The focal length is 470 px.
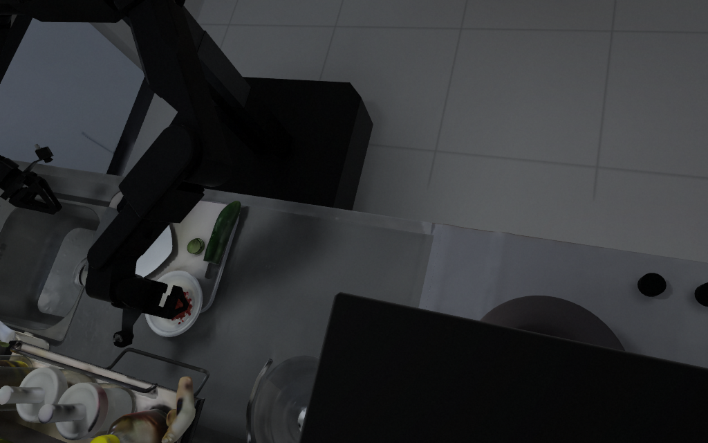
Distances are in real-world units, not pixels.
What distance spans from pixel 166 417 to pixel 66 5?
2.661 feet

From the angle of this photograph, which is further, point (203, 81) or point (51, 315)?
point (51, 315)

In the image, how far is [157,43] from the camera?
2.686ft

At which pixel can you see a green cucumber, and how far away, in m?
(221, 239), 1.085 m

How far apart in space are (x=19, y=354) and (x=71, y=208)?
64.1cm

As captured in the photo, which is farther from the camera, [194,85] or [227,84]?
[227,84]

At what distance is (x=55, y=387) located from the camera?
70.6 centimetres

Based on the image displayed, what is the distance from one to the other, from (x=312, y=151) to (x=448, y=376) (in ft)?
4.753

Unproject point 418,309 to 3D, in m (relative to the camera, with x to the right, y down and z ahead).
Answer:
(0.060, 0.082, 0.441)

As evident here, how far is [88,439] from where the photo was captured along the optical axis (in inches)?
29.97

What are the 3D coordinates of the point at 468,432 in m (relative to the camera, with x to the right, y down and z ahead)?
(0.096, 0.177, 0.395)

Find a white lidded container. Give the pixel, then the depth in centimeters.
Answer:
(88, 402), 69.0 centimeters

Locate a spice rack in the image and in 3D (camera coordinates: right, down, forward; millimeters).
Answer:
(162, 396), at (-305, 278, 751)

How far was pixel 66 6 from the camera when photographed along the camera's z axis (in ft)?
3.087

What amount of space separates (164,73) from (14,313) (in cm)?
103.1

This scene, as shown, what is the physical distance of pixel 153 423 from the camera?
0.694 meters

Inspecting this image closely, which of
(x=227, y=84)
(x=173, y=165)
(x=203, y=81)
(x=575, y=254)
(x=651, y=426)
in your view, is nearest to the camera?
(x=651, y=426)

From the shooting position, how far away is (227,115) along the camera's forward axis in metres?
1.568

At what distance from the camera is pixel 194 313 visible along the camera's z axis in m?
1.060

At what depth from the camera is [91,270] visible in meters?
0.863
